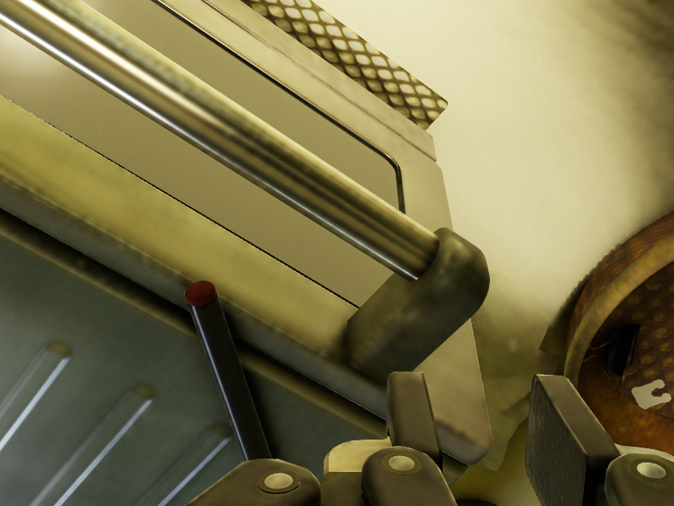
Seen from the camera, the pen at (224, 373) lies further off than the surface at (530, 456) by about 68 millimeters.
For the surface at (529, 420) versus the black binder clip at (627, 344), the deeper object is the black binder clip at (627, 344).
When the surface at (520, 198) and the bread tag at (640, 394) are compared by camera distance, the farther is the bread tag at (640, 394).
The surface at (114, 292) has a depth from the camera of 233 millimeters.
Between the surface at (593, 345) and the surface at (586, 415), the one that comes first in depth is the surface at (586, 415).
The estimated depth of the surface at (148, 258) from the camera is 229 millimeters.
